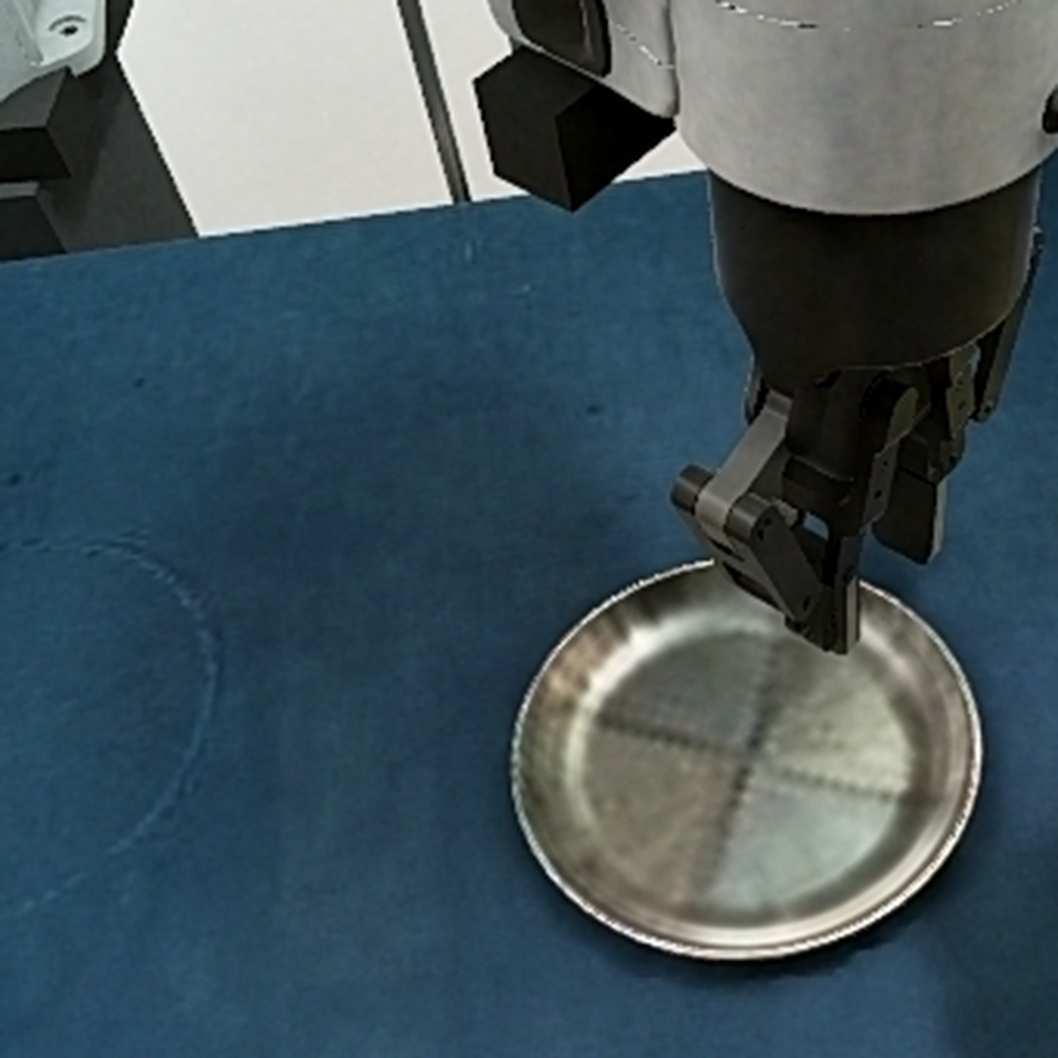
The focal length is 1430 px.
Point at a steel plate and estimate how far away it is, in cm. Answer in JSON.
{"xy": [659, 739], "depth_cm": 44.3}
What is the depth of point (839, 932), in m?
0.39
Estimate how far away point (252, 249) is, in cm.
59.7
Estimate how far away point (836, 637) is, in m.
0.43
